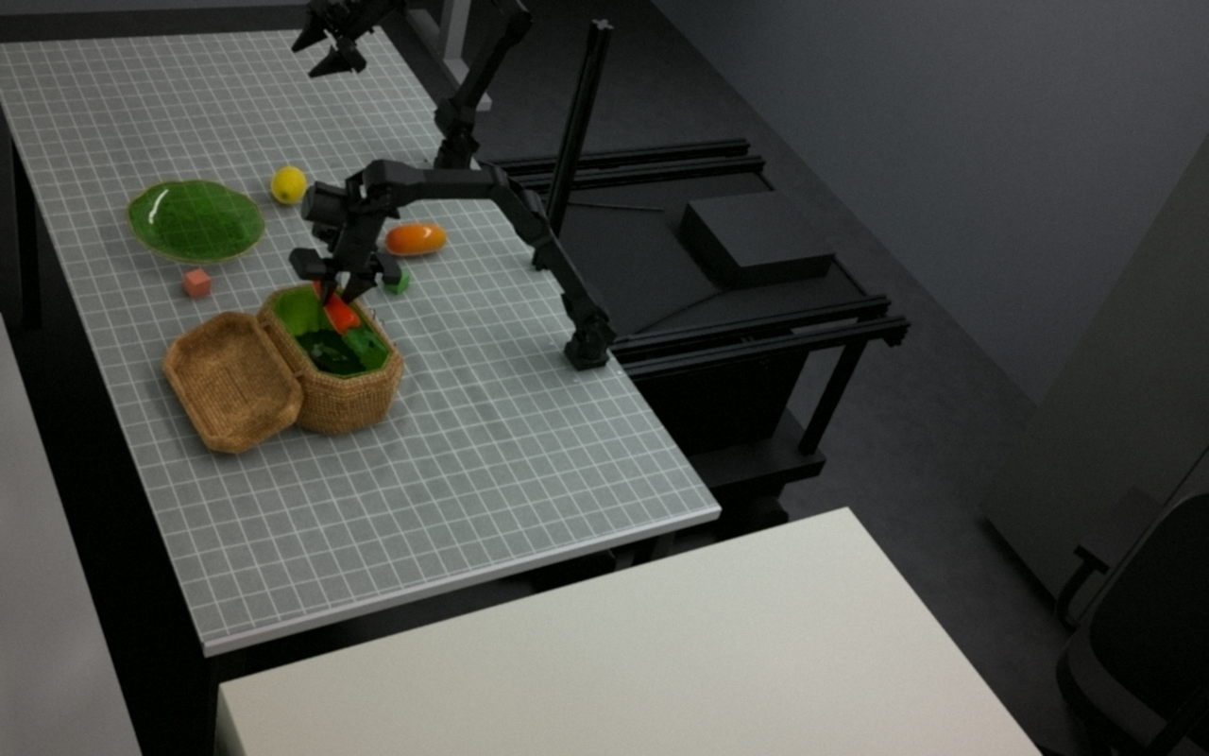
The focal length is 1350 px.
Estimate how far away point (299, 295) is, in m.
2.327
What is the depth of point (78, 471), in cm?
301.7
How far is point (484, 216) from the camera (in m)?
2.791
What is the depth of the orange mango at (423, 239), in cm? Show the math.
True size ≈ 12.1 cm
Edge pixels: (384, 239), (446, 239)
Size in pixels = 446 - 384 = 62 px
Depth = focal length * true size / size in pixels = 1350 * 12.1 / 62 = 263.5 cm
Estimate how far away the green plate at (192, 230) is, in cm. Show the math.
True size ≈ 24.5 cm
Edge pixels: (127, 222), (265, 222)
Size in pixels = 265 - 127 = 138 px
Depth = focal length * true size / size in pixels = 1350 * 24.5 / 138 = 239.7 cm
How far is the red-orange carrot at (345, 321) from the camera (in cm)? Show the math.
True size ≈ 11.7 cm
Edge pixels: (327, 303), (374, 351)
Size in pixels = sqrt((374 - 327)^2 + (351 - 303)^2) = 67 px
Depth = focal length * true size / size in pixels = 1350 * 11.7 / 67 = 235.7 cm
